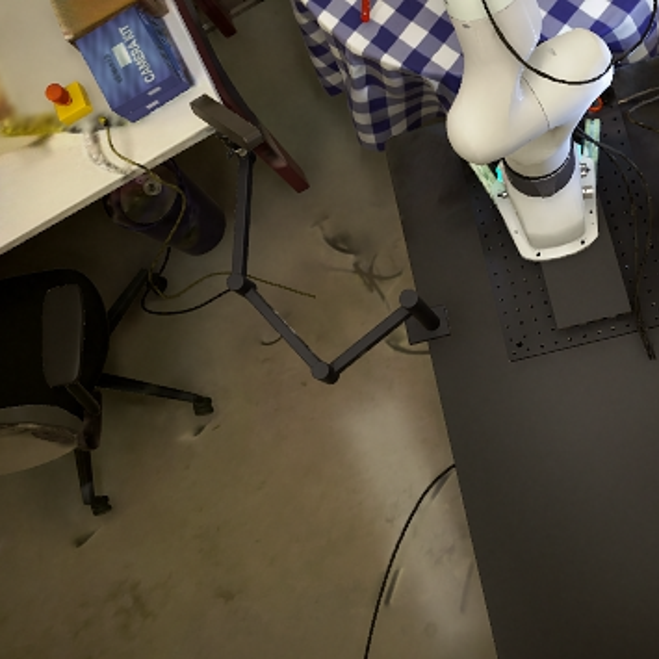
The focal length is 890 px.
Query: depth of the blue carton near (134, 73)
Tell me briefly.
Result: Roughly 6.1 feet from the viewpoint.
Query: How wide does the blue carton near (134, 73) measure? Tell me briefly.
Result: Around 0.5 feet, I'd say.
